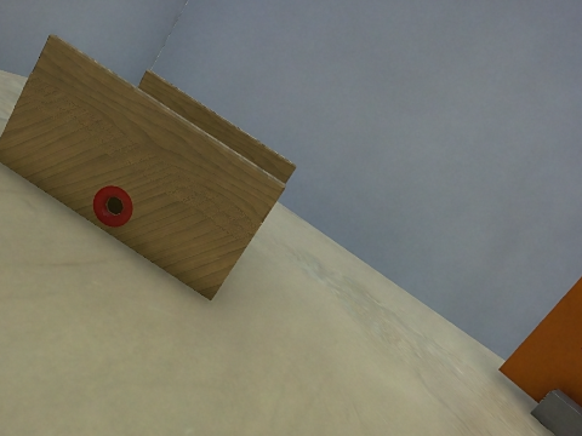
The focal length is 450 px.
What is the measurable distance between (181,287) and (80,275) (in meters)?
0.044

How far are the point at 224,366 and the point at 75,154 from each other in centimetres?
10.1

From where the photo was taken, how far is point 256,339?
176mm

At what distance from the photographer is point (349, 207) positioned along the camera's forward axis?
1.581 ft

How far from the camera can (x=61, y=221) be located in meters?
0.164

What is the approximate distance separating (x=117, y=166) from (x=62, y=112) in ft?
0.098

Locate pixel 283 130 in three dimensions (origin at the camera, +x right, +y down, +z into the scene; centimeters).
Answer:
(-0.9, -9.6, 49.0)

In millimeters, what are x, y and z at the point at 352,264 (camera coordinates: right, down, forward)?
(54, 42, 404)

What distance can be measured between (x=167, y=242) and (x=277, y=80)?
1.153ft

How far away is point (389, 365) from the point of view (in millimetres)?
240

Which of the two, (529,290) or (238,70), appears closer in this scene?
(529,290)

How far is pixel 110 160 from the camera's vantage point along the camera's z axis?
0.171m

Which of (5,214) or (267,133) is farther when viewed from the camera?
(267,133)

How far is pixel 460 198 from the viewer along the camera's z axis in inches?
18.07

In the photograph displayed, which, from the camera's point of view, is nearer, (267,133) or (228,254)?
(228,254)

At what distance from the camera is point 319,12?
18.58 inches

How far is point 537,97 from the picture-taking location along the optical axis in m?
0.438
